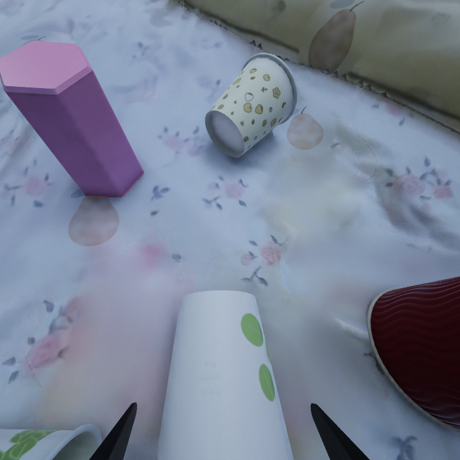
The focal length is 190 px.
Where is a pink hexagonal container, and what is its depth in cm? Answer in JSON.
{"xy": [79, 145], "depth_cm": 13.9}
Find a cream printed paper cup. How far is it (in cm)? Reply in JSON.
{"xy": [234, 118], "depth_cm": 17.0}
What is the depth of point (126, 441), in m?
0.085
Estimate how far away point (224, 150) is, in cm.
22.1
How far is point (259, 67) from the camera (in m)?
0.176
